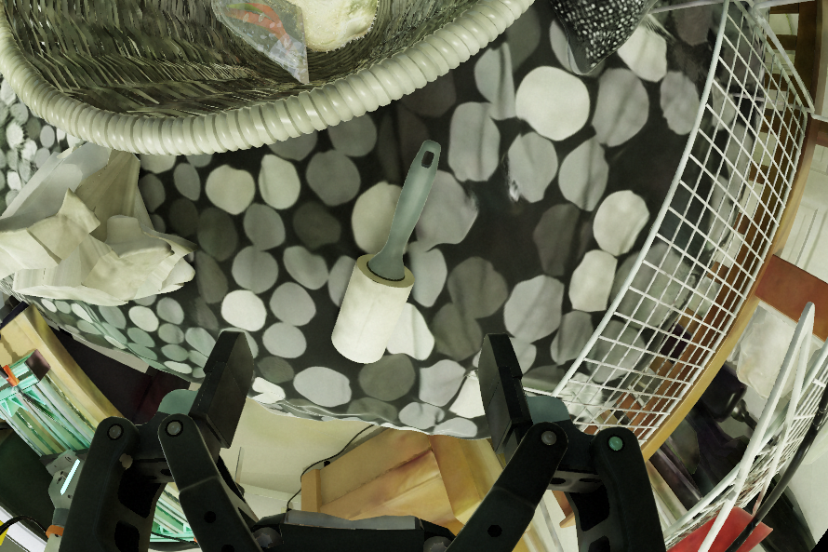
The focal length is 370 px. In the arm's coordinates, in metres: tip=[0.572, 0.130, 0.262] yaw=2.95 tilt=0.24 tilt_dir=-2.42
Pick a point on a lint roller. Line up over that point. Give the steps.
Lint roller: pixel (393, 280)
Where the gripper would land: (341, 179)
Offset right in the image ≈ 0.045 m
Offset up in the image ≈ -0.089 m
Image right, in the arm's axes = (cos(yaw), sin(yaw)) = (cos(2.95), sin(2.95)) = (-0.982, 0.190)
Image up, in the arm's axes = (-sin(yaw), cos(yaw)) = (-0.190, -0.982)
Move = offset right × image right + offset up × image up = 0.045 × (-0.982, 0.190) + (-0.089) × (-0.190, -0.982) = (-0.027, 0.096) m
Goal = tip + move = (0.572, 0.130) + (-0.027, 0.096) = (0.545, 0.226) m
Distance to move = √((-0.027)² + 0.096²) = 0.100 m
Lined up already (within 0.02 m)? 0.100 ≥ 0.02, so no
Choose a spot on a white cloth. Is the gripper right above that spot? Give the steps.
White cloth: pixel (73, 207)
Where the gripper would land: (341, 179)
Offset right in the image ≈ -0.196 m
Offset up in the image ≈ 0.026 m, ignoring height (the point only appears below the landing spot because of the viewpoint)
Image right, in the arm's axes = (cos(yaw), sin(yaw)) = (cos(2.95), sin(2.95)) = (-0.982, 0.190)
Image up, in the arm's axes = (-sin(yaw), cos(yaw)) = (-0.190, -0.982)
Move = offset right × image right + offset up × image up = -0.196 × (-0.982, 0.190) + 0.026 × (-0.190, -0.982) = (0.188, -0.063) m
Goal = tip + move = (0.572, 0.130) + (0.188, -0.063) = (0.760, 0.067) m
Distance to move = √(0.188² + (-0.063)²) = 0.198 m
Lined up (within 0.02 m)? 0.198 ≥ 0.02, so no
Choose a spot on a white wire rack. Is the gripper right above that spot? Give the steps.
White wire rack: pixel (594, 336)
Where the gripper would land: (341, 179)
Offset right in the image ≈ 0.223 m
Offset up in the image ≈ -0.119 m
Image right, in the arm's axes = (cos(yaw), sin(yaw)) = (cos(2.95), sin(2.95)) = (-0.982, 0.190)
Image up, in the arm's axes = (-sin(yaw), cos(yaw)) = (-0.190, -0.982)
Move = offset right × image right + offset up × image up = 0.223 × (-0.982, 0.190) + (-0.119) × (-0.190, -0.982) = (-0.196, 0.159) m
Goal = tip + move = (0.572, 0.130) + (-0.196, 0.159) = (0.376, 0.289) m
Distance to move = √((-0.196)² + 0.159²) = 0.252 m
Lined up (within 0.02 m)? 0.252 ≥ 0.02, so no
